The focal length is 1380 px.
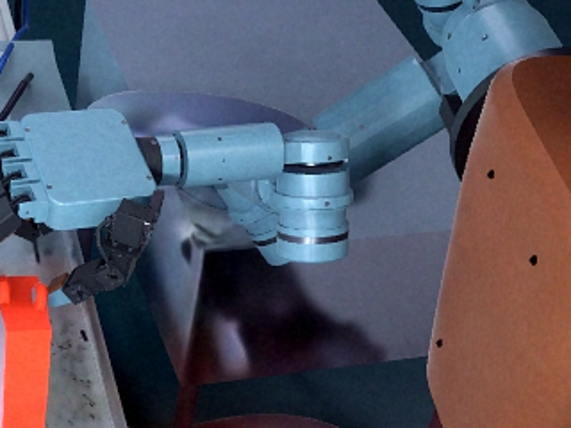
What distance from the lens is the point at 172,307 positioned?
181.8cm

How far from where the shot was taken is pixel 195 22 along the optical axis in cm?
210.8

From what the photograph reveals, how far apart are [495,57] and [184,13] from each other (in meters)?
0.983

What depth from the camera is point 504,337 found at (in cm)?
103.1

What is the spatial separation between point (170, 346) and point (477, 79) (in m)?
0.756

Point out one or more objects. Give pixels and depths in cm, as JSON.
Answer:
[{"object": "orange fabric strip", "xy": [25, 362], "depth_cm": 109.3}]

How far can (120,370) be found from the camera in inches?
104.00

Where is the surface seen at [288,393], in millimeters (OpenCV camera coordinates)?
(5, 348, 2674)

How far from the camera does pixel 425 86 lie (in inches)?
54.04

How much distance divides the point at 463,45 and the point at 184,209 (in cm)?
57.3

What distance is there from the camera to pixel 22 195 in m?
1.044

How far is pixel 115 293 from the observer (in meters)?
2.814

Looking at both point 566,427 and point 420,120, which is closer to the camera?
point 566,427

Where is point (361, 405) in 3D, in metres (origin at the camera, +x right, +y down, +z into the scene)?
(0.147, 0.372, 2.682)

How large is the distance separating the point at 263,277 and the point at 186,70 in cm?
40.6

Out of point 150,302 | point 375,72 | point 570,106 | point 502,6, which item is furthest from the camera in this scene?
point 375,72

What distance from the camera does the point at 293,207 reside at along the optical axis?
1168mm

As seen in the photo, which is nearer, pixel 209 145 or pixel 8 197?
pixel 8 197
